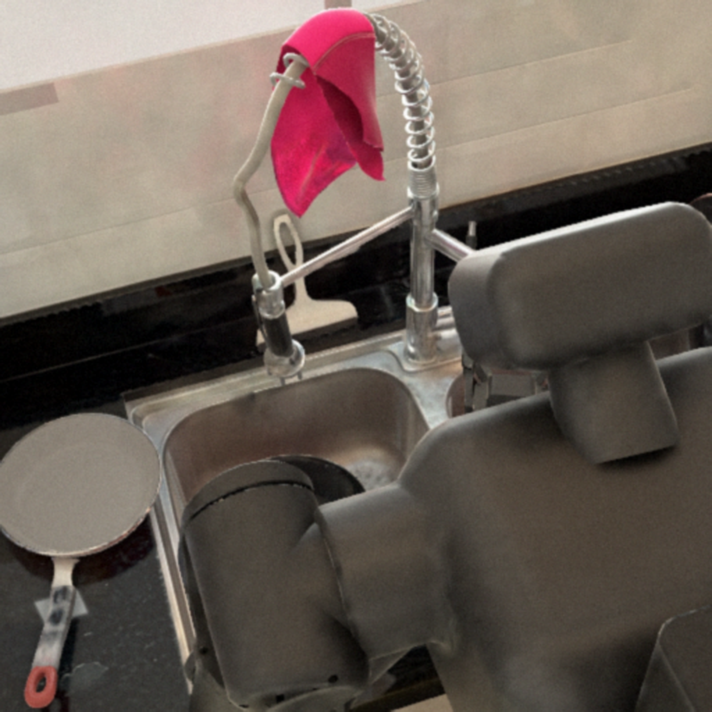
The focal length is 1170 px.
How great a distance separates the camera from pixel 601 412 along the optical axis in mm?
687

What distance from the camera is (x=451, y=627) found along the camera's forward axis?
0.69m

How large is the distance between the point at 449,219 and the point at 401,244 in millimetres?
73

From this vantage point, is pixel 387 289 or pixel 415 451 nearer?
pixel 415 451

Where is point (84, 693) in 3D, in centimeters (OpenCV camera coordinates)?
(-28.9, 35.9, 124.2)

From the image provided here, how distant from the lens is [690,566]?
0.63m

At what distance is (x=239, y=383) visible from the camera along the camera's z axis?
1.54m

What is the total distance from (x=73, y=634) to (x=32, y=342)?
40.2 cm

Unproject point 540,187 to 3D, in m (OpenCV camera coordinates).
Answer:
(0.251, -0.230, 1.588)

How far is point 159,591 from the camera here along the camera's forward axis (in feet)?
4.33

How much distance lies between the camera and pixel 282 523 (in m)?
0.70

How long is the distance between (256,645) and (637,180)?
44.68 inches

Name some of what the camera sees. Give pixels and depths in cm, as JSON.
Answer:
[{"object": "stainless steel double sink", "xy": [328, 355], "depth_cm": 156.5}, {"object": "grey frying pan", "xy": [42, 491], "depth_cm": 141.1}, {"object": "chrome spring tap", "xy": [449, 244], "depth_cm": 135.6}]

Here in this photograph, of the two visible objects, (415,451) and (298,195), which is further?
(298,195)

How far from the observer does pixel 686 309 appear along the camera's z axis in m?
0.69

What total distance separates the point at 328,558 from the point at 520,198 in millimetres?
981

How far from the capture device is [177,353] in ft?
5.09

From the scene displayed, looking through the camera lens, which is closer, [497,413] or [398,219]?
[497,413]
